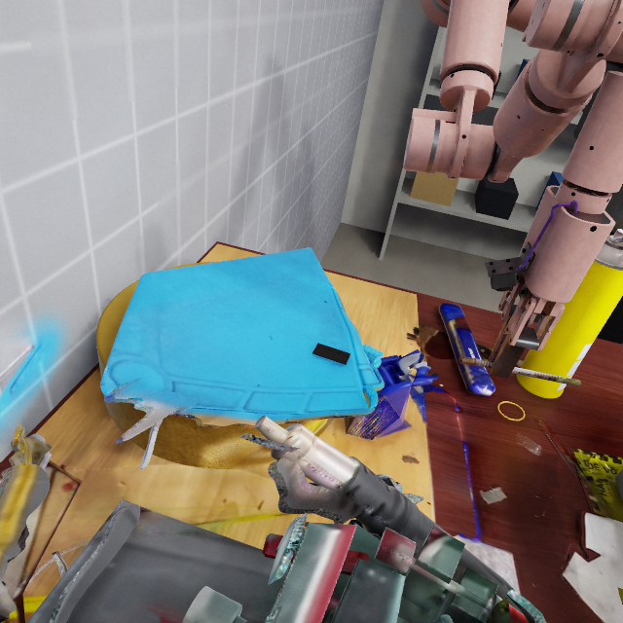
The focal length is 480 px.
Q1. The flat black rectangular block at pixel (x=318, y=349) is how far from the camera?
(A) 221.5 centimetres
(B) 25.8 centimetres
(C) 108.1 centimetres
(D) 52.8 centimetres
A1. (D)

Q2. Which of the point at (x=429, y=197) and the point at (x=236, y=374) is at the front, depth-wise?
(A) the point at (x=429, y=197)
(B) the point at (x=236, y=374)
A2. (B)

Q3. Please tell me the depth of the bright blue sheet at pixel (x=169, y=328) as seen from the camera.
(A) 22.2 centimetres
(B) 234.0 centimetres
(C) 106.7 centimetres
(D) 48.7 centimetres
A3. (D)

